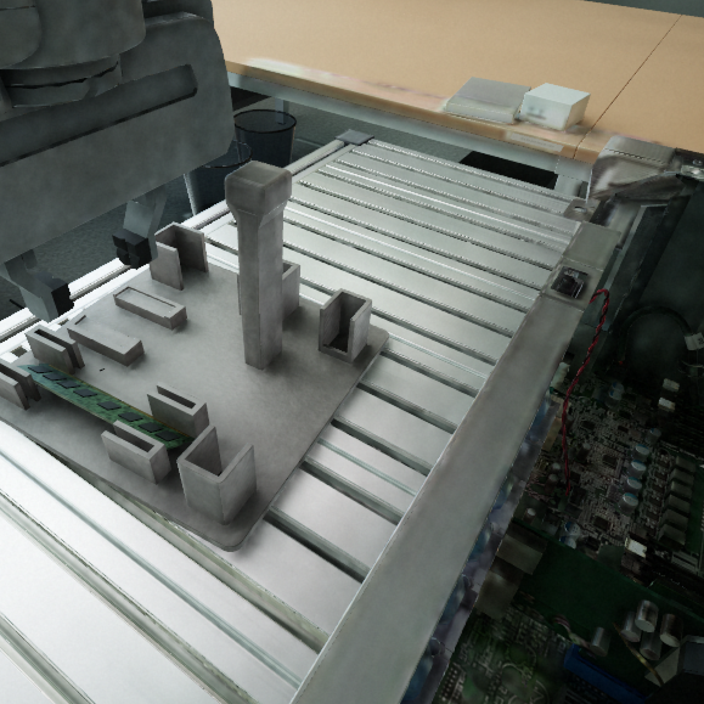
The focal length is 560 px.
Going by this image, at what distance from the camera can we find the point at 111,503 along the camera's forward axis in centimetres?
31.2

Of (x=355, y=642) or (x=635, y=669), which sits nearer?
(x=355, y=642)

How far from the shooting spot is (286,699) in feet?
0.82

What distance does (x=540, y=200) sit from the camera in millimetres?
642

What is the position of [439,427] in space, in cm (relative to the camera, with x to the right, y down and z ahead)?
(6.0, 5.1, 39.0)

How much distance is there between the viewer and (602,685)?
0.24 m

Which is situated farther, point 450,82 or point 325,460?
point 450,82

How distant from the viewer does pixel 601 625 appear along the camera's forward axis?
0.23 metres

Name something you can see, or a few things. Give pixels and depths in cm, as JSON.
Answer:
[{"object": "small box", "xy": [536, 102], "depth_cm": 93.4}, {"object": "flat grey box", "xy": [499, 105], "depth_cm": 97.1}, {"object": "grey parts holder tray", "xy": [173, 331], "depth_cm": 41.4}, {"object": "green memory module", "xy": [97, 406], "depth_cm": 33.7}]

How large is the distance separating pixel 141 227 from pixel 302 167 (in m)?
0.41

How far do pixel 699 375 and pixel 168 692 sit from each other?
1.175 ft

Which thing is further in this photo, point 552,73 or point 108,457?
point 552,73

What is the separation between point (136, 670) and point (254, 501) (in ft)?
0.31

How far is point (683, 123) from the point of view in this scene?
3.316 feet

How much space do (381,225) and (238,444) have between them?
12.28 inches

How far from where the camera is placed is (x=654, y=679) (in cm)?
22.0

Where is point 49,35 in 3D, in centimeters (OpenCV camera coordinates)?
(-10.2, -10.6, 17.7)

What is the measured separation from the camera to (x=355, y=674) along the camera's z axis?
103 millimetres
